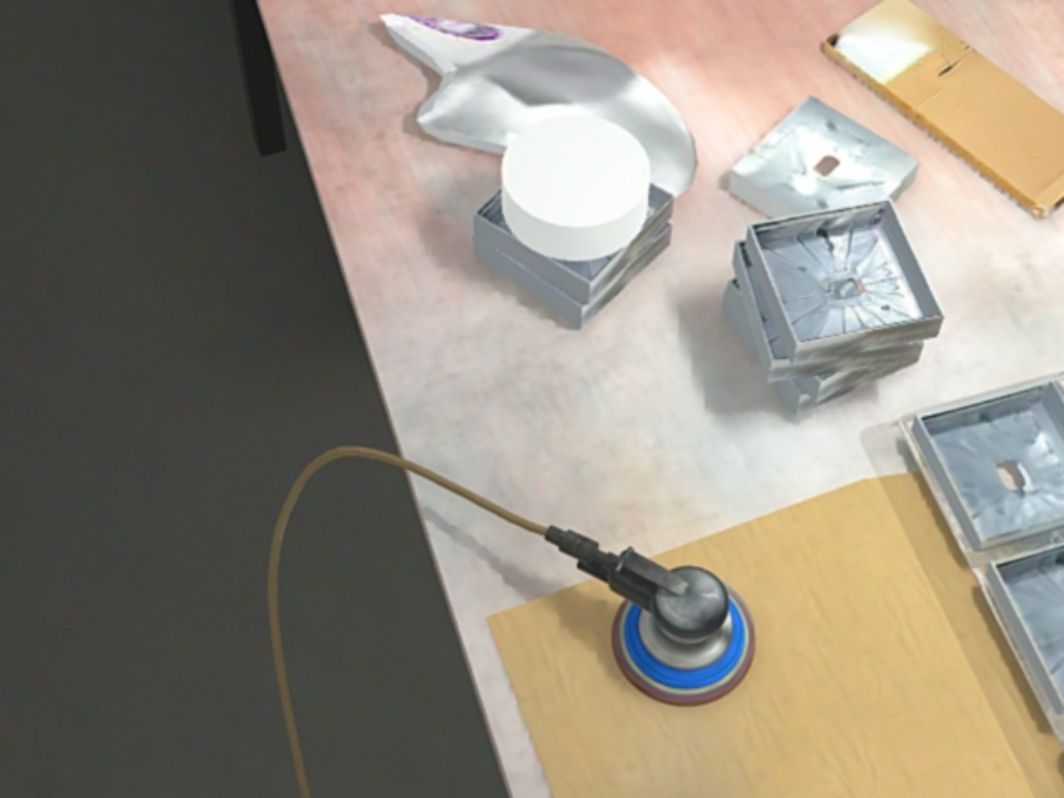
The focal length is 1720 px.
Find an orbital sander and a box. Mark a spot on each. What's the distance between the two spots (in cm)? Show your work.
Orbital sander: at (679, 660), depth ≈ 133.6 cm
Box: at (795, 243), depth ≈ 150.2 cm
Gap across the image ≈ 34.7 cm
Depth gap = 150.2 - 133.6 = 16.6 cm
Distance = √(gap across the image² + depth gap²) = √(34.7² + 16.6²) = 38.5 cm
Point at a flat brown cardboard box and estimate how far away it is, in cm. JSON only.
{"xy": [951, 70], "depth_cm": 175.7}
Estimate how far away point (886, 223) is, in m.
1.517
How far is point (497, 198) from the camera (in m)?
1.572
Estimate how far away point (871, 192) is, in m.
1.634
